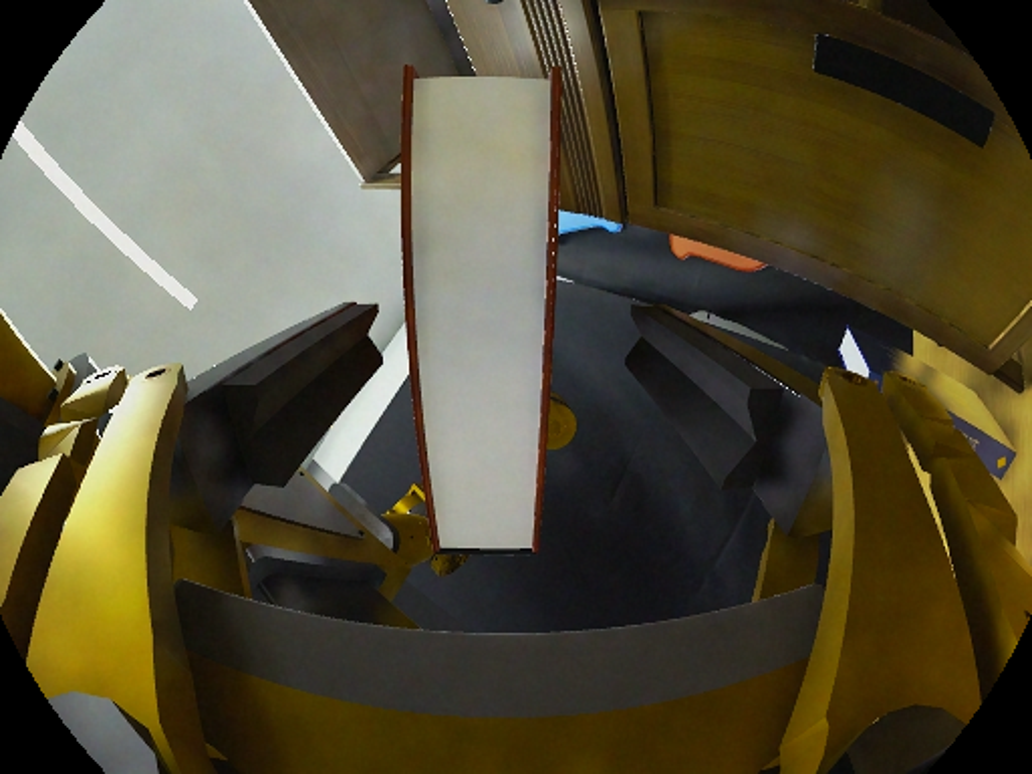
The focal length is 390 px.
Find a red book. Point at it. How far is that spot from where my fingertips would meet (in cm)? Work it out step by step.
Where the fingertips would meet: pixel (504, 323), depth ≈ 13.0 cm
Red book: pixel (468, 275), depth ≈ 9.8 cm
Ahead = object depth - fingertip depth = 9.8 - 13.0 = -3.2 cm
Right of the fingertips ≈ -0.8 cm
Down from the fingertips ≈ -0.8 cm
Total distance = √(ahead² + right² + down²) = √((-3.2)² + (-0.8)² + (-0.8)²) = 3.4 cm
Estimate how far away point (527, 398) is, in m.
0.113
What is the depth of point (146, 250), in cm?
92.3
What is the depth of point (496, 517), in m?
0.131
